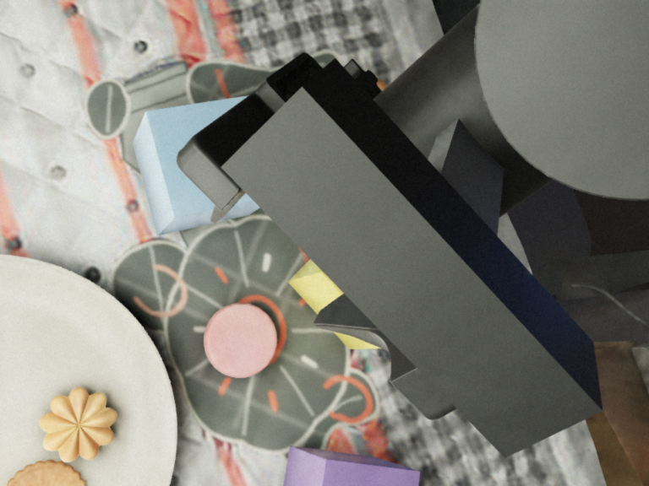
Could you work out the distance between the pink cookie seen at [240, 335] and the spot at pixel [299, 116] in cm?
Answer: Roughly 29.9 centimeters
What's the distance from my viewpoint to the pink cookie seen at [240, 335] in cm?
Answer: Roughly 41.3 centimeters
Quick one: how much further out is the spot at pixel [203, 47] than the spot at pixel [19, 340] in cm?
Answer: Roughly 7.1 centimeters
